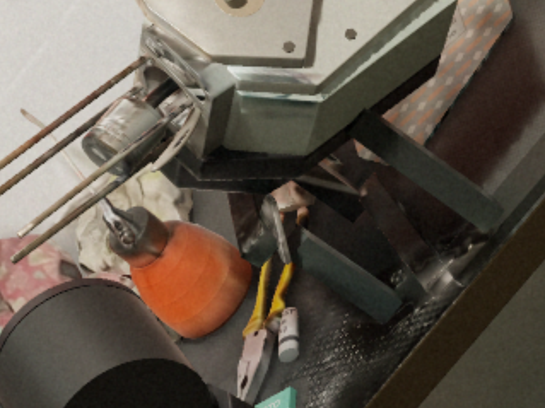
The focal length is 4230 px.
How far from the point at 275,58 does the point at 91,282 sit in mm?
439

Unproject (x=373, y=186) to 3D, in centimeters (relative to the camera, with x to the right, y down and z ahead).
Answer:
(8.5, -1.4, 357.2)

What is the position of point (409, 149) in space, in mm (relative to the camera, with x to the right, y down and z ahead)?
(108, -43, 3355)

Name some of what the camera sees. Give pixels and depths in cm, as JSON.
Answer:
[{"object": "orange oil can", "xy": [199, 296], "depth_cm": 363.1}]

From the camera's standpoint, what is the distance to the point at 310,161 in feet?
10.944

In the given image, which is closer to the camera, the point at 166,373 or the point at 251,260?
the point at 166,373

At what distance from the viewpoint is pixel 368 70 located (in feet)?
10.725

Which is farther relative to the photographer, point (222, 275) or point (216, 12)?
point (222, 275)

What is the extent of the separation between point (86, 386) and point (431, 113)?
0.886 meters

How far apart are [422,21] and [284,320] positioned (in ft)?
1.263

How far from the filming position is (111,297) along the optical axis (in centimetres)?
282.3

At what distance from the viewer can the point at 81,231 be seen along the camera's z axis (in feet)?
12.597

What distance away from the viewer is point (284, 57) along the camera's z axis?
3221 mm

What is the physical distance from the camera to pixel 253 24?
10.600ft

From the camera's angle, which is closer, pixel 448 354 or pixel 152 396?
pixel 152 396

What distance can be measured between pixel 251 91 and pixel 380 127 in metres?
0.142

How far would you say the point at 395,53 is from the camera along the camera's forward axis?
10.784 feet

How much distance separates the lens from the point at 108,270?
3821 mm
